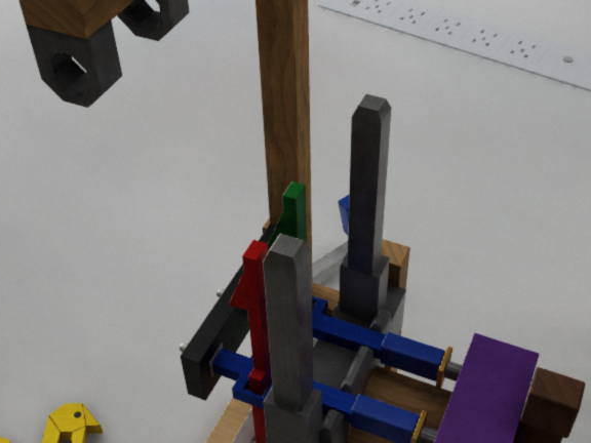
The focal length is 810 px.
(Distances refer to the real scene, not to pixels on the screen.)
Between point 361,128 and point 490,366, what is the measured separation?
9.8 cm

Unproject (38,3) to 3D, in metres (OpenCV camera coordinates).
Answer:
(-0.065, -0.055, 0.208)

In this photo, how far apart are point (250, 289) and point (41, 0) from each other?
0.106 meters

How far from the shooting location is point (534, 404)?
0.258 m

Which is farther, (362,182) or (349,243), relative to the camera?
(349,243)

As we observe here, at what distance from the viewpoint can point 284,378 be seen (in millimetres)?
251

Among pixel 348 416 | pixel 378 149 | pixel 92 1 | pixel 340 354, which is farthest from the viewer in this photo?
pixel 340 354

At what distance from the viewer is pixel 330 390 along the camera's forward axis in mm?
291

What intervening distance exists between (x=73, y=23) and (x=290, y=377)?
0.394 feet

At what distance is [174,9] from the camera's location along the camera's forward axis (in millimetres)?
244

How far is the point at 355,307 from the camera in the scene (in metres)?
0.318

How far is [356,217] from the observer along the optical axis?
0.285m

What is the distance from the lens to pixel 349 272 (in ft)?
1.004

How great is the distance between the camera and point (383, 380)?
310mm

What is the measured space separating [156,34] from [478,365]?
6.16 inches

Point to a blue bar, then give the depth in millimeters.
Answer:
(406, 357), 299 millimeters

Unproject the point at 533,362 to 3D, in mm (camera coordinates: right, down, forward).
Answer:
(84, 50, 286)

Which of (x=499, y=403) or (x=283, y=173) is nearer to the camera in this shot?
(x=499, y=403)
